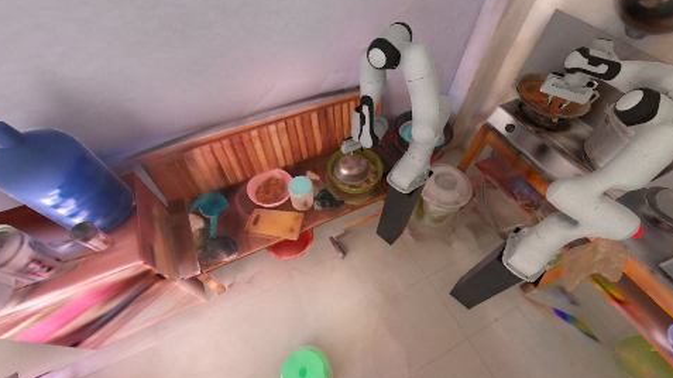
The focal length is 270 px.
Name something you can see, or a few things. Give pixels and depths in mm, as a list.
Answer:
- green tapered cylinder (302, 367): 1349 mm
- light brown irregular sheet (594, 253): 1228 mm
- green basin (368, 155): 1789 mm

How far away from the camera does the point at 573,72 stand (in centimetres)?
109.3

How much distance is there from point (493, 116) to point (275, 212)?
1365 millimetres

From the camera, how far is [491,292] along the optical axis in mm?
1403

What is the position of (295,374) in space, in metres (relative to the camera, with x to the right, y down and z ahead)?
(-0.200, 0.907, 1.332)

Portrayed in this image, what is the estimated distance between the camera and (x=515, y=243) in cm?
112.9

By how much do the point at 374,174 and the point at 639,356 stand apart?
1.679 meters

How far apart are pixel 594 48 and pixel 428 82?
76.1 cm

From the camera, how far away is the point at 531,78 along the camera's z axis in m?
1.539

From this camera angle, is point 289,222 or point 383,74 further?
point 289,222

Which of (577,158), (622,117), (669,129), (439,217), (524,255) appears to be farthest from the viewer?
(439,217)

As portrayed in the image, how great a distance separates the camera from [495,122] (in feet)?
5.071

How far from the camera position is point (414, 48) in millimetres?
937

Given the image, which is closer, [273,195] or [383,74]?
[383,74]

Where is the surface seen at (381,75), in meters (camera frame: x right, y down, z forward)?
(0.179, -0.449, 1.093)

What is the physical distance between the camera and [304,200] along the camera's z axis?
1.544 metres

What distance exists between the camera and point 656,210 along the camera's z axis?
126.3cm

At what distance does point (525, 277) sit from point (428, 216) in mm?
841
